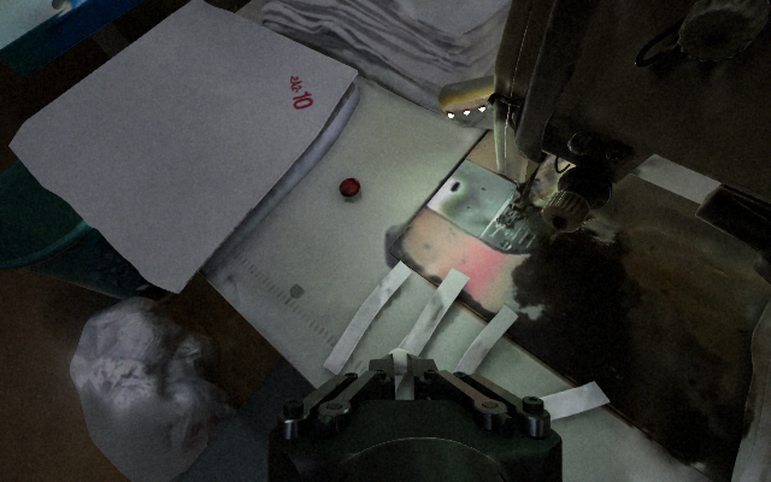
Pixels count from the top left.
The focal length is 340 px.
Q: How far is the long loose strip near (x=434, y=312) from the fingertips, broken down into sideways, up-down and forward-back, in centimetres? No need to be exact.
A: 3 cm right; 2 cm up; 3 cm forward.
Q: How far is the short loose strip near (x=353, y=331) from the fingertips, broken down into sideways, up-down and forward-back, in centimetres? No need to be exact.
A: 3 cm left; 1 cm up; 4 cm forward.
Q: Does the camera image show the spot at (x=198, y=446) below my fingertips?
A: Yes.
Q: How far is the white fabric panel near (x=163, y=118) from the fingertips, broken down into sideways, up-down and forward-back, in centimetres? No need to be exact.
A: 26 cm left; 22 cm up; 15 cm forward.
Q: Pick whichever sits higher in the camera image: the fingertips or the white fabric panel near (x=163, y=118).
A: The white fabric panel near (x=163, y=118).
